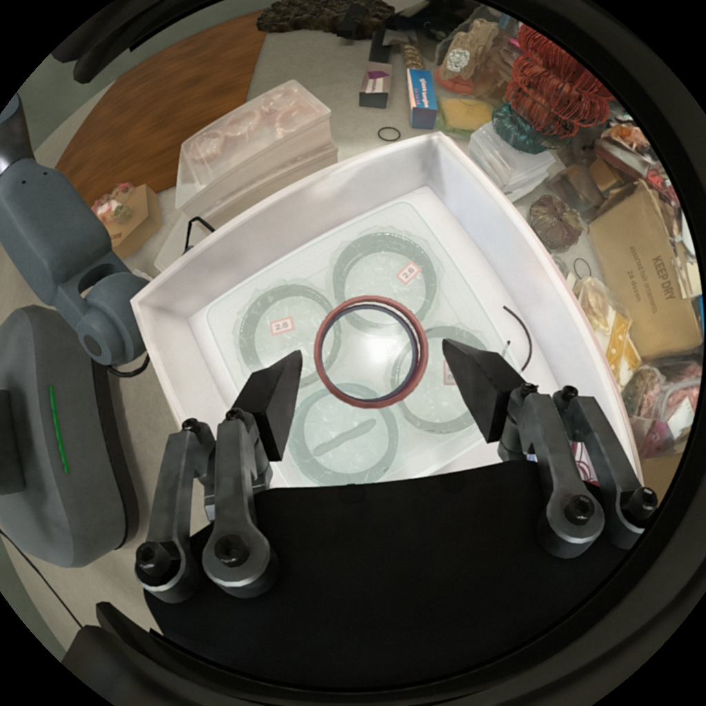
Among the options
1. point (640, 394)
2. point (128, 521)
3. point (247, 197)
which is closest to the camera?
point (247, 197)

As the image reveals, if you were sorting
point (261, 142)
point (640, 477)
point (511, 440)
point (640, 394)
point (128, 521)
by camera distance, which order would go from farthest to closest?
point (128, 521) > point (640, 394) > point (261, 142) > point (640, 477) > point (511, 440)

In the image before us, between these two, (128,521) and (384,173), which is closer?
(384,173)

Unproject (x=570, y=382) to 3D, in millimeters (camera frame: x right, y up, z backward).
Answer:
(150, -21, -163)

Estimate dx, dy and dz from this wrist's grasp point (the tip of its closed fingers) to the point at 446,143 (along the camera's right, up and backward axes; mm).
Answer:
(53, 136, -13)

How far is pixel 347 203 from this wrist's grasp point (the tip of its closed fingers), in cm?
10.5

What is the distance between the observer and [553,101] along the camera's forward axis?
9.59 inches

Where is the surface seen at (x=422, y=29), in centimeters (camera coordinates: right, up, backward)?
(22.3, 103.3, -50.2)

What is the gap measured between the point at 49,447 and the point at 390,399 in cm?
58.2

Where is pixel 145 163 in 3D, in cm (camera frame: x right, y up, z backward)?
(-62.7, 57.3, -59.6)

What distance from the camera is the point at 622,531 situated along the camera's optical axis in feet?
0.09

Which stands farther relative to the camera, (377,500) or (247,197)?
(247,197)

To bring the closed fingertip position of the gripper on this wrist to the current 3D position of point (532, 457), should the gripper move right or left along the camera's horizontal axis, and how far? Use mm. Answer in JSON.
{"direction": "right", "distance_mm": 116}

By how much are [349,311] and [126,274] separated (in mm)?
250

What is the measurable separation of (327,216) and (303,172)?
251mm

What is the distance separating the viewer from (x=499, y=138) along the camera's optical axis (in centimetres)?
43.1

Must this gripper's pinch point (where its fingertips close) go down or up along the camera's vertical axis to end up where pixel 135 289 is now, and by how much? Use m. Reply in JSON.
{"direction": "up", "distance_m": 0.059}

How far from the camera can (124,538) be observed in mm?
412

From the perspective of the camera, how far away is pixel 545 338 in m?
0.17

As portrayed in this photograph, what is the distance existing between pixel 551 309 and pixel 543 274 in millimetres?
23

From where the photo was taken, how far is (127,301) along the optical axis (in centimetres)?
21.7

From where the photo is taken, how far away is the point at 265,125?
302 mm

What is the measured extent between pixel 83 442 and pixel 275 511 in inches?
24.02

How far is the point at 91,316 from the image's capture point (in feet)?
0.64

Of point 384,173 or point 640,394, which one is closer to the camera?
point 384,173

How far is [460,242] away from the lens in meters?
0.19

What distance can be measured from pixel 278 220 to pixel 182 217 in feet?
1.65
